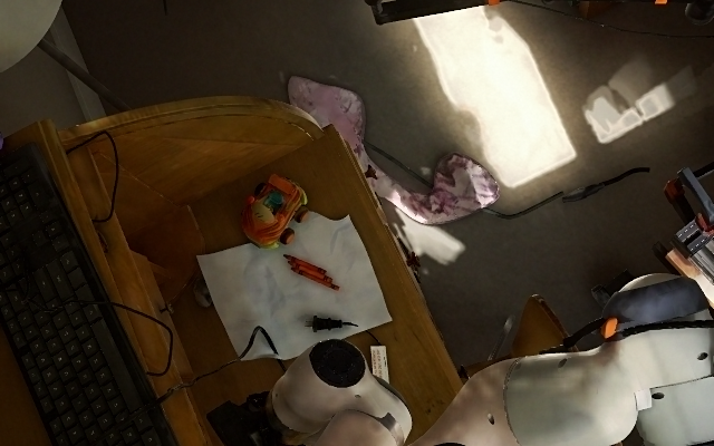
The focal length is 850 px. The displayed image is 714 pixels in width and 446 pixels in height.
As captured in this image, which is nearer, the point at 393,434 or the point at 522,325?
the point at 393,434

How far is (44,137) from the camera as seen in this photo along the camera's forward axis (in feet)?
3.603

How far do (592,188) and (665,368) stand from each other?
4.240 feet

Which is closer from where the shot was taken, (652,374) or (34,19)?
(652,374)

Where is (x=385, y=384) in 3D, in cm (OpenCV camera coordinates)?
(3.7, 21.0, 111.2)

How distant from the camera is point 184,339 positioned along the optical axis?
57.15 inches

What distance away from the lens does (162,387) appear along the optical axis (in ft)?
3.440

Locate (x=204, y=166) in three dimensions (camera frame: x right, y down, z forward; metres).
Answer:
(-0.248, -0.092, 1.392)

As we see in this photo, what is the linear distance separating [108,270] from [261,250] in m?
0.428

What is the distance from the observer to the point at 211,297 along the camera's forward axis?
141.4 cm

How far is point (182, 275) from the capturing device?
4.782 ft

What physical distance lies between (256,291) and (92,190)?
39.0 centimetres

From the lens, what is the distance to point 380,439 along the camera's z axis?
105.0 cm

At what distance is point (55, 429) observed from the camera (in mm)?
984

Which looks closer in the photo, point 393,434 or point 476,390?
point 476,390

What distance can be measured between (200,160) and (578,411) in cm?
75.6

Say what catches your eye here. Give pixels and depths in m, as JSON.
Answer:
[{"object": "black power cord", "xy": [170, 393], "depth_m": 0.985}, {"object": "orange colorful toy", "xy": [270, 221], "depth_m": 1.407}]

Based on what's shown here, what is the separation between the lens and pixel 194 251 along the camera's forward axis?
4.802 feet
